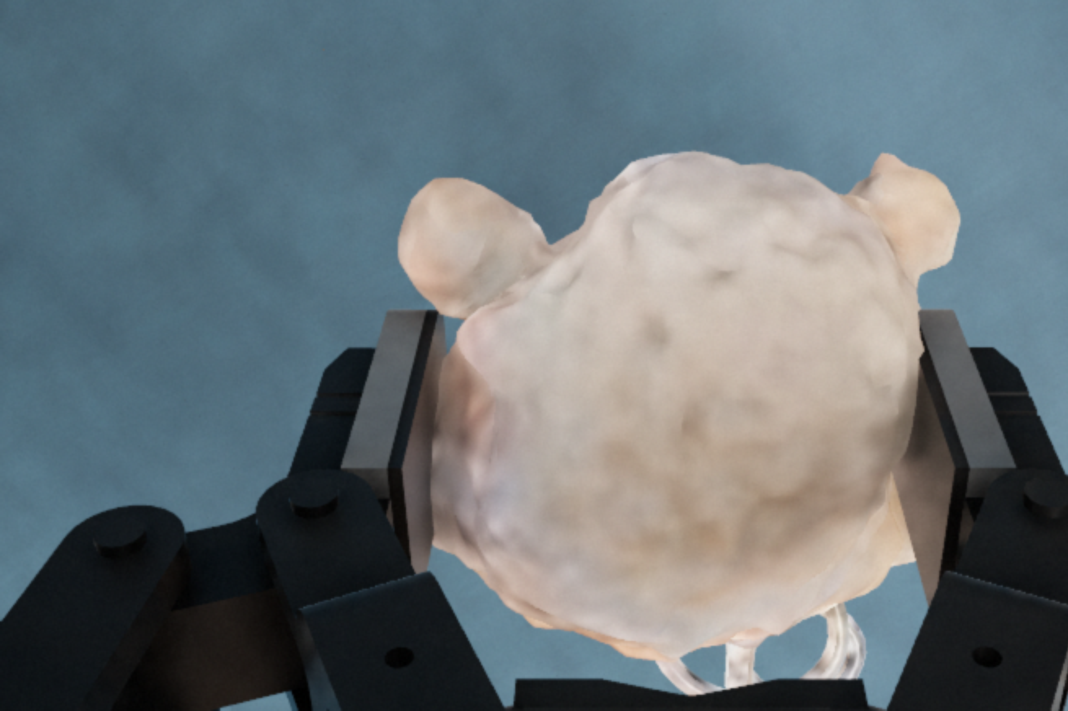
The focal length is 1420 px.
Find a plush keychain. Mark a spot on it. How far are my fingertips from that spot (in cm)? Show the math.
Where the fingertips would meet: at (668, 377), depth ≈ 18.8 cm
Plush keychain: at (697, 401), depth ≈ 16.0 cm
Ahead = object depth − fingertip depth = 16.0 − 18.8 = -2.8 cm
Right of the fingertips ≈ 0.2 cm
Down from the fingertips ≈ 0.2 cm
Distance = √(ahead² + right² + down²) = √((-2.8)² + 0.2² + 0.2²) = 2.8 cm
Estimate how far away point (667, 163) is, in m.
0.170
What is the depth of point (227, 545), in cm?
14.7
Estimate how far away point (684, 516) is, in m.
0.163
